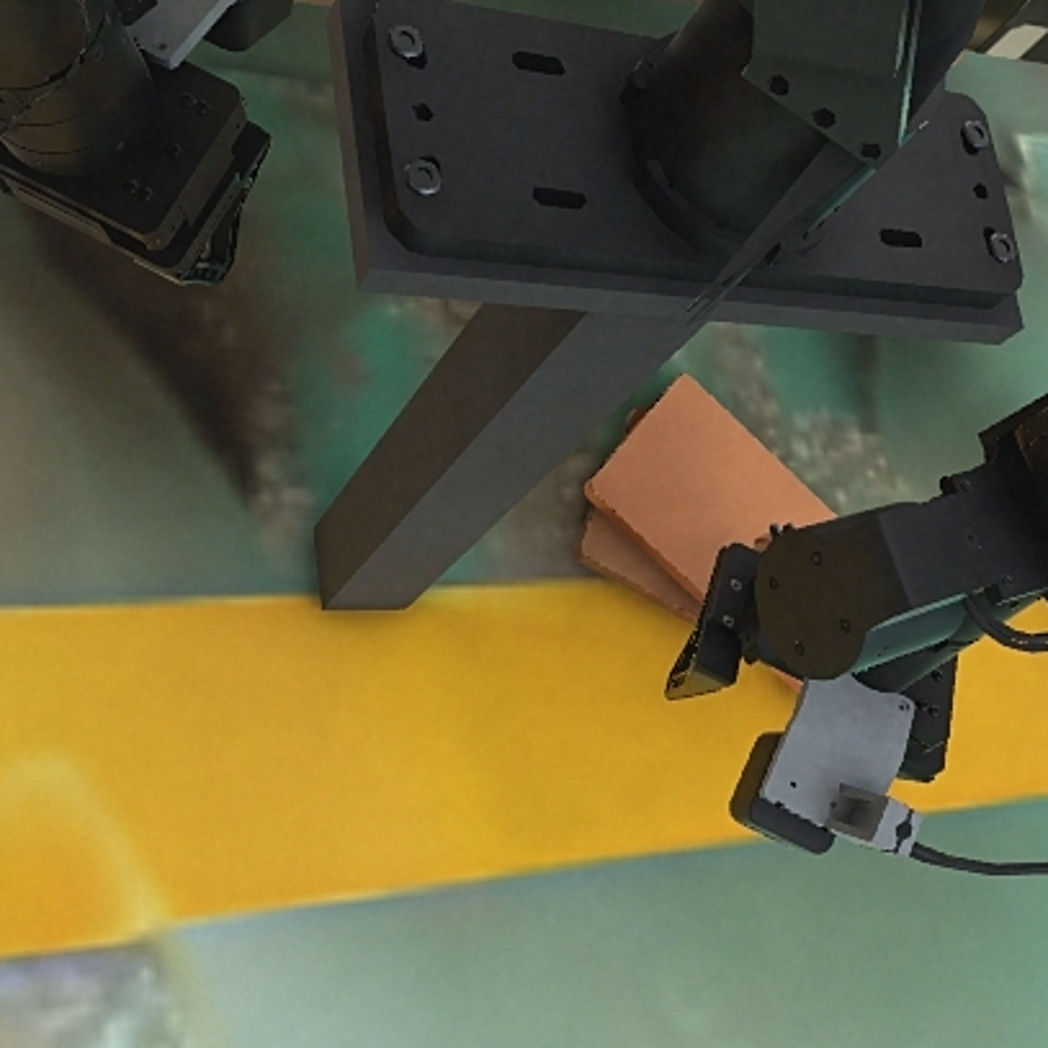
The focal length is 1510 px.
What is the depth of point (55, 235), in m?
0.72
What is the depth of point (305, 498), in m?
0.74
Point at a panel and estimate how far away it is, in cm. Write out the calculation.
Location: (598, 554)
Opposite edges: (582, 528), (678, 617)
Apparent size = √((678 − 582)² + (617 − 528)²) = 131 px
Real size ≈ 7.2 cm
Distance = focal length × real size / apparent size = 1510 × 7.2 / 131 = 83.0 cm
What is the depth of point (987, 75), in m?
1.05
